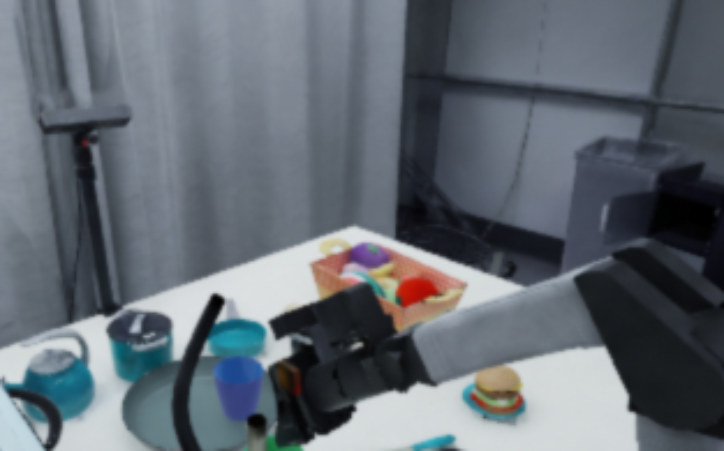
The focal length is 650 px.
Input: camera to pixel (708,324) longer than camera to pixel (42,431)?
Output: no
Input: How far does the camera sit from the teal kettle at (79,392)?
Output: The teal kettle at (79,392) is at a depth of 953mm.
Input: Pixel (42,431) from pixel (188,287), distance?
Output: The distance of pixel (42,431) from pixel (188,287) is about 523mm.
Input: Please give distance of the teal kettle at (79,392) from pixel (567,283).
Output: The distance from the teal kettle at (79,392) to pixel (567,283) is 770mm.
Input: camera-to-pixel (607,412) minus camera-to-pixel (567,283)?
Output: The offset in depth of pixel (607,412) relative to pixel (567,283) is 565mm.
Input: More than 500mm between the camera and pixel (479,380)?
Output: yes
